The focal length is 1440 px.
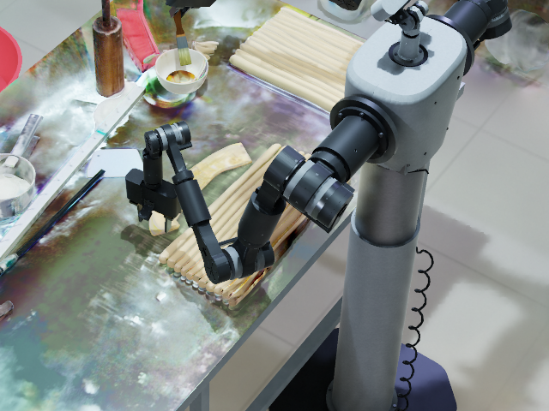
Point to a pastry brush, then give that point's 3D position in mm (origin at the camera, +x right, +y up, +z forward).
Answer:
[179,38], at (-265, 469, 4017)

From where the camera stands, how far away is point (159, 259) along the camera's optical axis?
142.34 inches

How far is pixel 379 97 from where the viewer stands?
3.195 metres

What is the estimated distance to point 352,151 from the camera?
3.149 metres

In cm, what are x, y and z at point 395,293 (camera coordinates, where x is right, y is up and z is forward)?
(31.8, -23.2, 378.3)

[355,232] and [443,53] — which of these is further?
[355,232]

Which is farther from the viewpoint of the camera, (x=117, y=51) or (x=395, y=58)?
(x=117, y=51)

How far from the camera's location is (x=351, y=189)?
314.3 cm

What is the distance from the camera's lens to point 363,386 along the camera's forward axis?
13.379 feet

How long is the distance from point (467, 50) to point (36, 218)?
3.903ft

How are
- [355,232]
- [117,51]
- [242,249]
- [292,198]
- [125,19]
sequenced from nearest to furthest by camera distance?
[292,198], [242,249], [355,232], [117,51], [125,19]

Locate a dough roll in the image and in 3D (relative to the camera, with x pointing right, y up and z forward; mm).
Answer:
(306, 32), at (95, 508, 4222)

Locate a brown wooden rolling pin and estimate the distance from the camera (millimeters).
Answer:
[110,45], 3900 millimeters

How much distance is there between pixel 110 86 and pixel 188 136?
2.057ft

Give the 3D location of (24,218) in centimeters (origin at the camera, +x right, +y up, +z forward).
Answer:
(-64.3, -3.4, 369.1)

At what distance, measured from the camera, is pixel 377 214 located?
3.572 metres

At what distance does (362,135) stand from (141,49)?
1.150 metres

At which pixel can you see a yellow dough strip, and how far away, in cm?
(216, 159), 388.1 cm

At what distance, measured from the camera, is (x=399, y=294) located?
12.459 feet

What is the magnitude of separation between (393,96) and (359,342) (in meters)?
0.979

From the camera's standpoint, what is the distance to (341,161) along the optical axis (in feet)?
10.328
